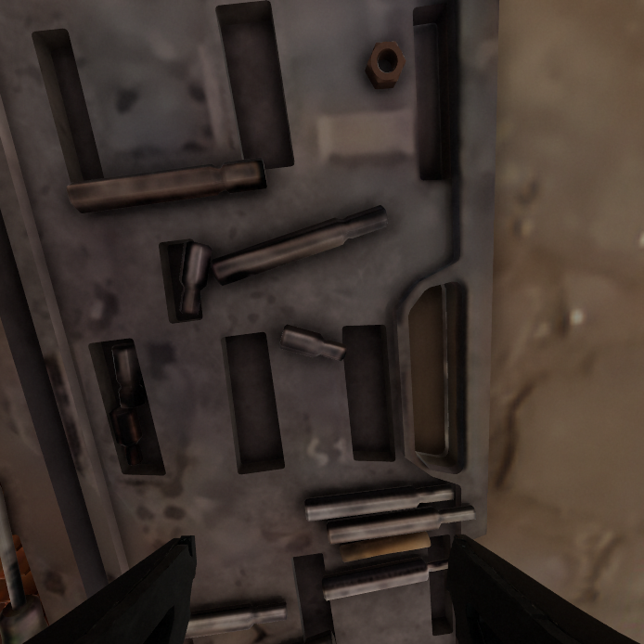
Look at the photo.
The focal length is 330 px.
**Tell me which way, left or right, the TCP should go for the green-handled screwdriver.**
Left.

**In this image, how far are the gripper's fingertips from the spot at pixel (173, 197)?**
About 13.4 cm.

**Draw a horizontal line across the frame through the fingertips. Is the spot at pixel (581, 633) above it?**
No.

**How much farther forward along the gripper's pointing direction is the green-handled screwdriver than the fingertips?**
About 4.9 cm.

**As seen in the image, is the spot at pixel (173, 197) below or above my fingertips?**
Above.

